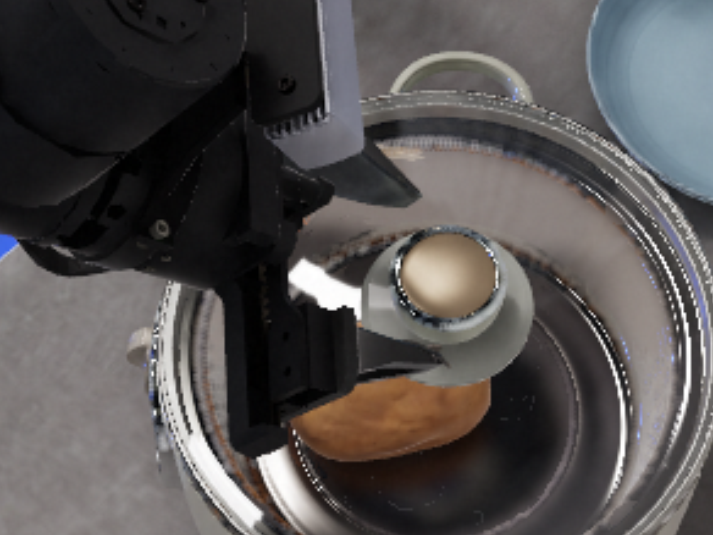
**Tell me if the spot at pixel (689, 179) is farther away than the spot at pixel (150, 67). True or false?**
True

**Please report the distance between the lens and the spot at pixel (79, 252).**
41.5 cm

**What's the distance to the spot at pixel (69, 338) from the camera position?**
71.6 cm

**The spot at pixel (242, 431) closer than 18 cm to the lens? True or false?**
False

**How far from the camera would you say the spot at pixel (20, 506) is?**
67.5 cm

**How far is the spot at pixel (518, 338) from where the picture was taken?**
52.7 cm

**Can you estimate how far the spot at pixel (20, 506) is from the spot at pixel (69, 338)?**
9.3 cm

